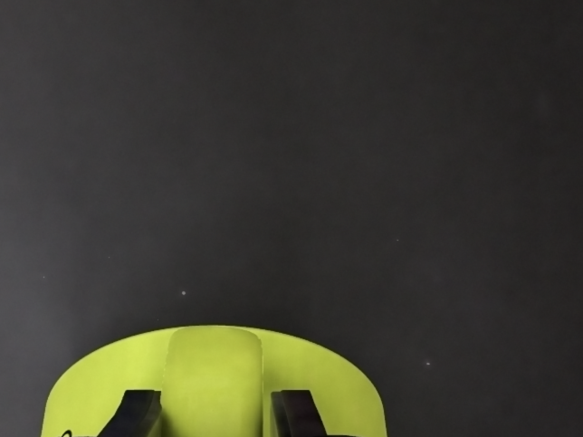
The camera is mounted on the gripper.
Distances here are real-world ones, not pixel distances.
Q: what is distance between the point at column 298, row 224 and the point at column 176, row 183
A: Around 3.4 cm.
Q: Estimate the distance between the camera and the point at column 189, row 297.
A: Around 26.9 cm.
Q: Find the distance between the point at column 336, row 106 and the camera.
A: Around 26.4 cm.
Q: distance between the point at column 376, row 48 and the point at column 143, row 146?
A: Around 6.6 cm.
Q: Distance, the point at column 189, row 297 to the point at column 336, row 106?
A: Around 6.4 cm.
Q: Tell me the distance from the viewpoint to the point at column 298, row 224.
A: Around 26.8 cm.
Q: Guess how far the point at column 121, row 61 is from the lens.
A: Around 26.1 cm.
